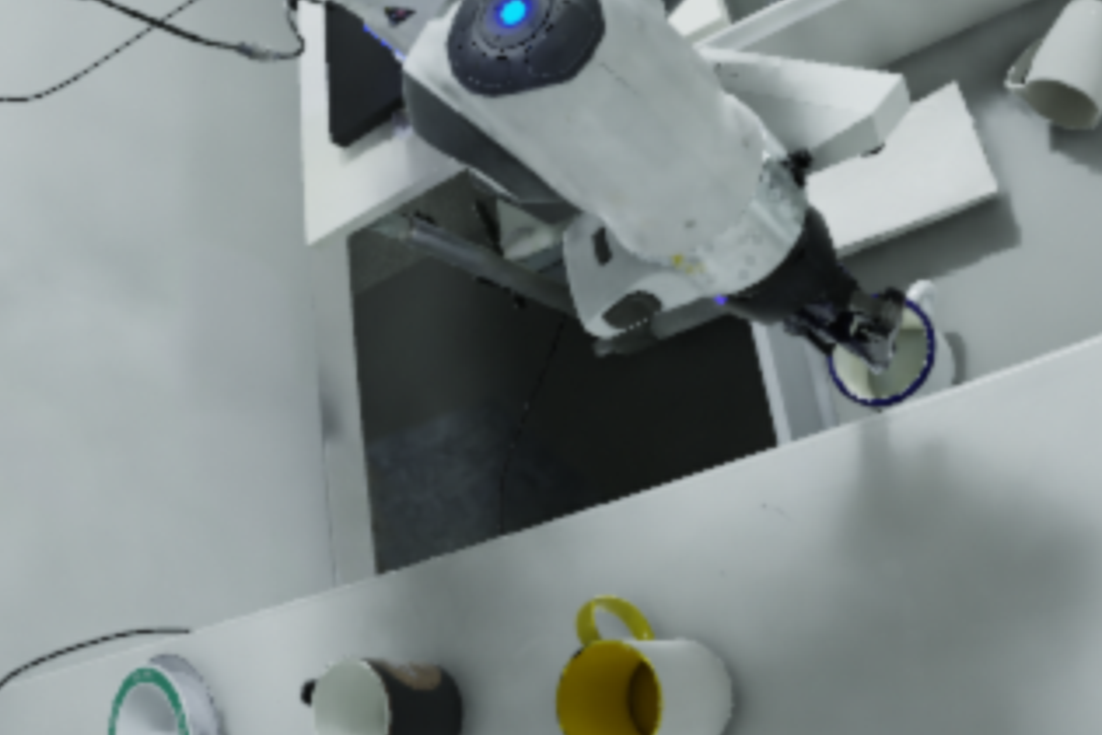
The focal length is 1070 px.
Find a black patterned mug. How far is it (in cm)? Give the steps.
Position in the image: (344, 694)
Edges: (311, 714), (464, 714)
Apparent span = 464 − 311 = 153 px
Real span ≈ 12.5 cm
Depth = focal length × real span ÷ apparent span = 1070 × 12.5 ÷ 153 = 87.4 cm
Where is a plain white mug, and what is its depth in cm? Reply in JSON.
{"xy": [1075, 64], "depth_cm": 76.9}
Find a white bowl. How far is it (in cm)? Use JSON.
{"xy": [162, 719], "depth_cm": 107.5}
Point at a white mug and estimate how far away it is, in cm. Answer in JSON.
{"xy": [638, 694], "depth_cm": 74.7}
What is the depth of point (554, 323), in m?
2.034
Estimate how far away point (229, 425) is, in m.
1.992
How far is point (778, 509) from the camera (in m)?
0.725
